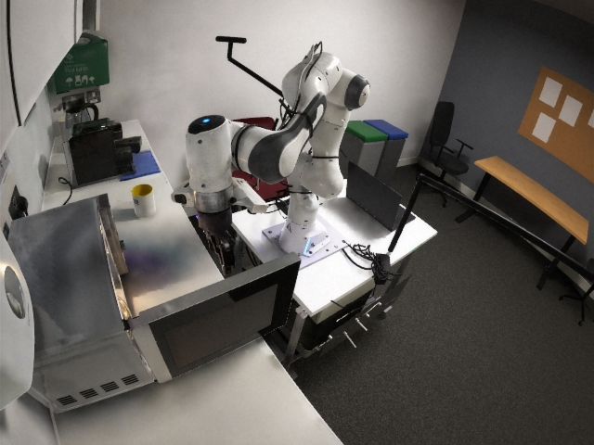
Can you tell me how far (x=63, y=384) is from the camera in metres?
0.39

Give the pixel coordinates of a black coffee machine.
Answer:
[87,138]

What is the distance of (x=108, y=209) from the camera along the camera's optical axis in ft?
2.14

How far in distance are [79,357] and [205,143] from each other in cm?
43.6

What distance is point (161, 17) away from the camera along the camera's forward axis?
142.1cm

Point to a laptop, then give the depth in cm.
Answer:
[383, 201], 136.4 cm

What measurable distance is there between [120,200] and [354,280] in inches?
38.62

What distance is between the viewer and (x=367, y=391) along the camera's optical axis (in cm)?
149.8

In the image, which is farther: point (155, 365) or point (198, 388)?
point (198, 388)

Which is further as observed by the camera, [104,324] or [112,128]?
[112,128]

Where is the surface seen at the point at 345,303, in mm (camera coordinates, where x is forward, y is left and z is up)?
(1373, -227, -379)

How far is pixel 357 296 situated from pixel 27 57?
146.2 centimetres

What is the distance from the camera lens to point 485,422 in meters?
1.33

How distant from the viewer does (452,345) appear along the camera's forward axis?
1.80m

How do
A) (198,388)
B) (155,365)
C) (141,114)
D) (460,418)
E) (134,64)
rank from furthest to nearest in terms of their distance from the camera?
1. (141,114)
2. (134,64)
3. (460,418)
4. (198,388)
5. (155,365)

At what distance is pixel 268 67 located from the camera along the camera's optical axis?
2.07 metres

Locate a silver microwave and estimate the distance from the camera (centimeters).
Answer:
(74, 287), 45.3 centimeters

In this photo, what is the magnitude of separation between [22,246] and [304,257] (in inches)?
37.83

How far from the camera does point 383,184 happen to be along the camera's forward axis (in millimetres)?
1307

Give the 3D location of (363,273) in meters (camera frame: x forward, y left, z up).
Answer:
(1.191, -0.267, -0.203)

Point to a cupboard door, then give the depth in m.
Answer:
(38,58), 0.147 m
